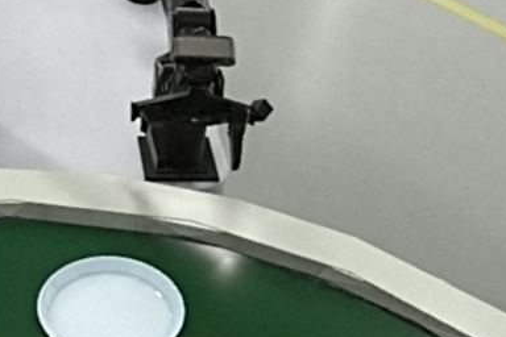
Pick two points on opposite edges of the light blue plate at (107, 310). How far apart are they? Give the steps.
Real size ≈ 17.9 cm
Edge pixels: (38, 310), (184, 310)
Size in the image = 184 − 38 = 146 px
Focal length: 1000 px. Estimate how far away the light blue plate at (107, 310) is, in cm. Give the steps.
Distance = focal length × real size ÷ size in the image = 1000 × 17.9 ÷ 146 = 122.6 cm
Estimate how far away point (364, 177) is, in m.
2.886
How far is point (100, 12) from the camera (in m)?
1.778
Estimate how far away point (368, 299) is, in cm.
132.9
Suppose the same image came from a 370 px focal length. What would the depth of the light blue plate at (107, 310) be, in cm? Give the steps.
Distance = focal length × real size ÷ size in the image = 370 × 17.9 ÷ 146 = 45.4 cm
